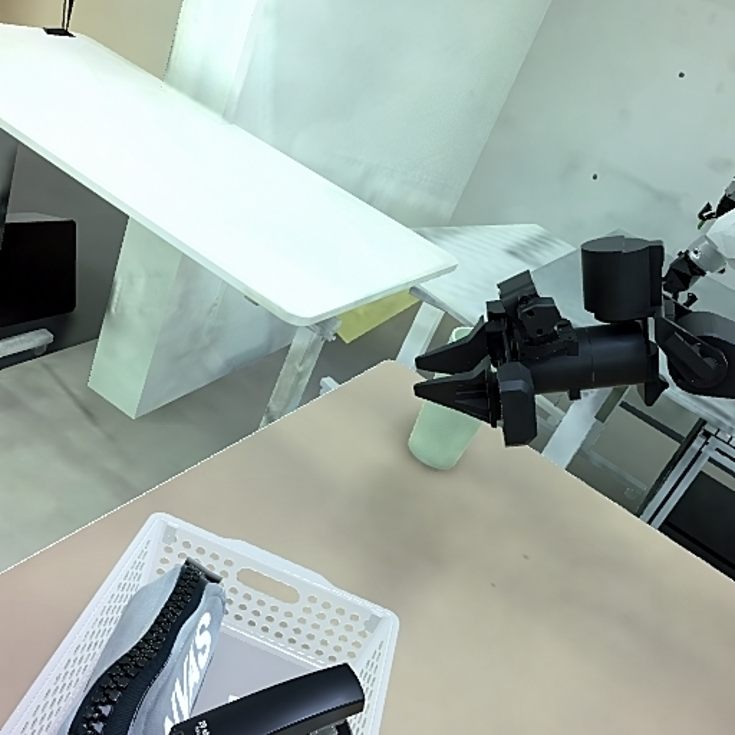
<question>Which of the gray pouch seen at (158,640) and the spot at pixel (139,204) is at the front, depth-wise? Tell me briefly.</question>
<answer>That's the gray pouch seen at (158,640).</answer>
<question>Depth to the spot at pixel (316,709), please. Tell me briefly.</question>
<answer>I'd say 1.5 ft.</answer>
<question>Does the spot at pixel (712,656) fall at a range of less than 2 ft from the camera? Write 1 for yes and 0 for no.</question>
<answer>0</answer>
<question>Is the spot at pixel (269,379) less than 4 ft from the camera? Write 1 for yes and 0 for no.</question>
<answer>0</answer>
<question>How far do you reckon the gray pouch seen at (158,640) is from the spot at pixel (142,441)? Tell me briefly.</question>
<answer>That's roughly 5.7 ft.</answer>
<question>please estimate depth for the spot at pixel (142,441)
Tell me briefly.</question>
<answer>Depth: 7.1 ft.</answer>
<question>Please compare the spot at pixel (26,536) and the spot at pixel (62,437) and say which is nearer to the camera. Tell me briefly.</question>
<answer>The nearer one is the spot at pixel (26,536).</answer>
